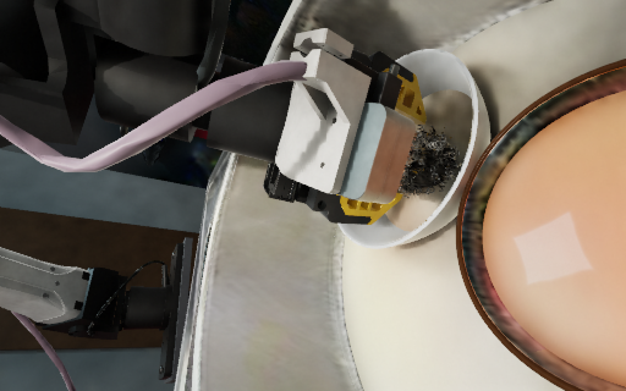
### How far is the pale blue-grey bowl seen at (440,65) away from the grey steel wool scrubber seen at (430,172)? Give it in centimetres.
7.1cm

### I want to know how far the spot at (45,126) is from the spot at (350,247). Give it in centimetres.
23.4cm

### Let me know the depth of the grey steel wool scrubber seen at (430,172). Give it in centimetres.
21.9cm

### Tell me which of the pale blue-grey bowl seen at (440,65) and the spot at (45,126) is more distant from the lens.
The pale blue-grey bowl seen at (440,65)

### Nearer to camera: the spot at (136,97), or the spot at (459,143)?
The spot at (136,97)

